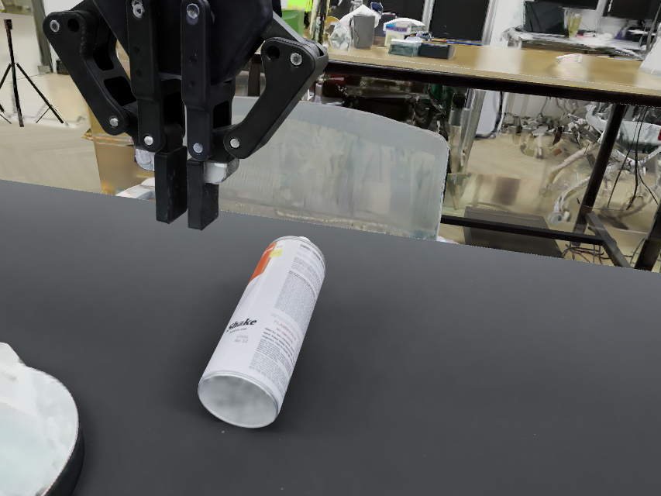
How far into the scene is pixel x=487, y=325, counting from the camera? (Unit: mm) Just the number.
464
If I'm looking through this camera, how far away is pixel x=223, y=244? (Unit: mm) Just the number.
558
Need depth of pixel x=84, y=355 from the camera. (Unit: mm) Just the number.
384
